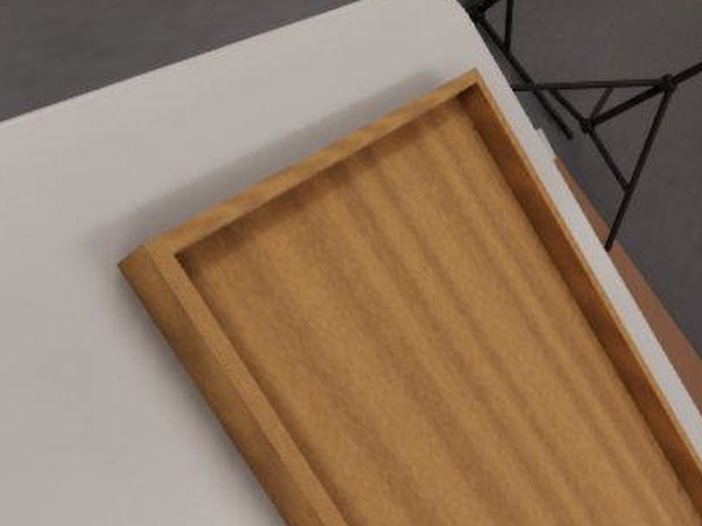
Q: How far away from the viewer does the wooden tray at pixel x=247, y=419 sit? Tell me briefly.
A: Close to 9.7 in.
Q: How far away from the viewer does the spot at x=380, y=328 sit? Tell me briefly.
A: Close to 12.5 in.
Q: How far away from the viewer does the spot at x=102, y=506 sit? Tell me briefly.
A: Close to 8.8 in.
